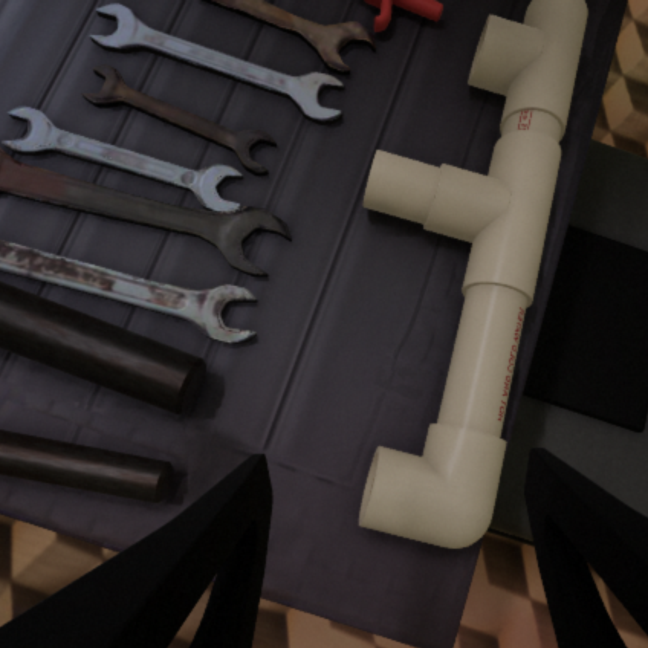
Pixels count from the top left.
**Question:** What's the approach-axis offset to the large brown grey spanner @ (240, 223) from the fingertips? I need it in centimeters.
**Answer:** 19.7

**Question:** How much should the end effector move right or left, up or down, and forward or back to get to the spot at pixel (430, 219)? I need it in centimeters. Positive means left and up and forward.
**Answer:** -2.3, +0.6, +18.9

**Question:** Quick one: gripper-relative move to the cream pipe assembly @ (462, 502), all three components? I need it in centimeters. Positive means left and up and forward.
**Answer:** -3.4, -9.4, +8.2

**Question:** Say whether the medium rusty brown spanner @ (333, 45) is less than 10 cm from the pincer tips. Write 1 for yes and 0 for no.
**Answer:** 0

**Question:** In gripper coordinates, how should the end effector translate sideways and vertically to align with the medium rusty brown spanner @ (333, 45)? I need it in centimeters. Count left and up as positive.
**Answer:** +3.2, +8.7

